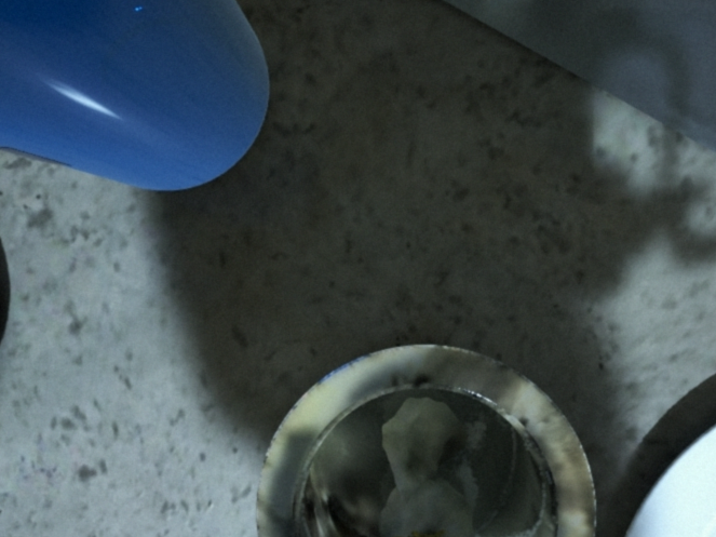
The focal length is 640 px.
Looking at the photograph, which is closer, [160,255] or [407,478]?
[407,478]

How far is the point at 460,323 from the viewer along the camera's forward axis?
0.291 meters

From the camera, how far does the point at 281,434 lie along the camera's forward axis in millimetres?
216

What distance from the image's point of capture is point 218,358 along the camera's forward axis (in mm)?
297

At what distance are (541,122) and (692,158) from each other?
70 mm

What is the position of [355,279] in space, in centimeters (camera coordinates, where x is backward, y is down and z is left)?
(-29.3, 0.5, 0.1)

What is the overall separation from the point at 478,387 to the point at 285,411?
0.114 meters

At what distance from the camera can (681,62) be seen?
283 mm

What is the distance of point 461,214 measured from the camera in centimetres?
29.1

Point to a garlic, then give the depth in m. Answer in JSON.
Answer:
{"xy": [407, 434], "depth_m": 0.270}

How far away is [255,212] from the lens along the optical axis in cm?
29.6

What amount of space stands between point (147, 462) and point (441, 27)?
0.795ft

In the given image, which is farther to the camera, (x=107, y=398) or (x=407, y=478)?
(x=107, y=398)

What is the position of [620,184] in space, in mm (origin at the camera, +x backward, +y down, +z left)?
(-287, -38, -119)

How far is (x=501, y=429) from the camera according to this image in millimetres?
289

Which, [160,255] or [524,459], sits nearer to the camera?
[524,459]

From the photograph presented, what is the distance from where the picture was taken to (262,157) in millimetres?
295

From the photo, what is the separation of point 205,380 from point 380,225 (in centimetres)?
10.9
